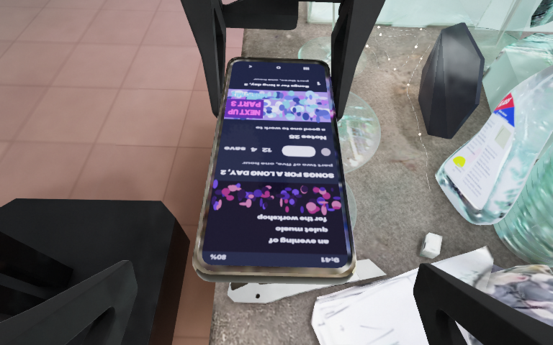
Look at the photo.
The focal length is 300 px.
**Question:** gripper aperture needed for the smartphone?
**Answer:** 7.2 centimetres

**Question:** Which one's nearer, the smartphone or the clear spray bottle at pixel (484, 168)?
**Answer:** The smartphone

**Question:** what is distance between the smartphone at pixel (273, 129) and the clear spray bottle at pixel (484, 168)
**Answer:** 30.0 centimetres

